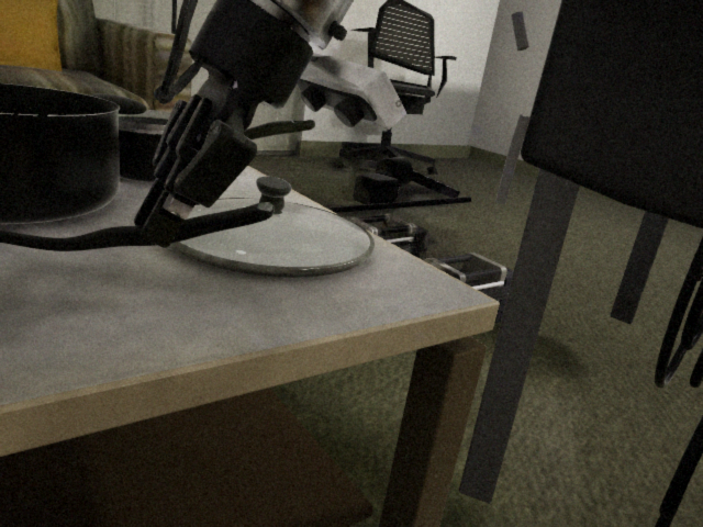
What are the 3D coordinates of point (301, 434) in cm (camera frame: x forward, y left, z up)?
(74.5, 6.8, -23.2)

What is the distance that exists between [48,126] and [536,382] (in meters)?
1.138

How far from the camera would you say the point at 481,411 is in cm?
26.6

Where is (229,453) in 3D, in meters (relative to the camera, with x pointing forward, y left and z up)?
(0.690, 0.154, -0.240)

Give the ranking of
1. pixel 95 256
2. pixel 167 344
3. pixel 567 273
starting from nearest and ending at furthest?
pixel 167 344
pixel 95 256
pixel 567 273

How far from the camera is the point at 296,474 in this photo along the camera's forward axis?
673 mm

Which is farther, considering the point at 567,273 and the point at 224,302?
the point at 567,273

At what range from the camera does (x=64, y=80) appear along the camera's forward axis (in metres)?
1.656

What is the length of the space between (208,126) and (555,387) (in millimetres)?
1148

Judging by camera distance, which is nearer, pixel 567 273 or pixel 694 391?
pixel 694 391

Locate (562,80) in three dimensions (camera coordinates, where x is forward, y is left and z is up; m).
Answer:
(0.206, -0.079, 0.069)

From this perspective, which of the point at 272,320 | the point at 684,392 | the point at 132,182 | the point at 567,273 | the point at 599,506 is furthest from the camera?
the point at 567,273

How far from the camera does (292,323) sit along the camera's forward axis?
434mm

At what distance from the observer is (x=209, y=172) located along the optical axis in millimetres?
355

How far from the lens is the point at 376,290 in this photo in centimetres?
52.0

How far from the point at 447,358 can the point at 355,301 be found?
11.5cm

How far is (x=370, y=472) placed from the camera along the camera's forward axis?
93.2cm

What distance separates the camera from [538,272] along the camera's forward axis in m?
0.238

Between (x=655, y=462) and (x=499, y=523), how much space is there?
415mm

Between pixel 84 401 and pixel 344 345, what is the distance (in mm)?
188

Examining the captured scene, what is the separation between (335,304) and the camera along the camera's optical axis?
0.477 m

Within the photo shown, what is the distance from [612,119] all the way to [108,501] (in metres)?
0.618

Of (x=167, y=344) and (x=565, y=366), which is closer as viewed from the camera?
(x=167, y=344)
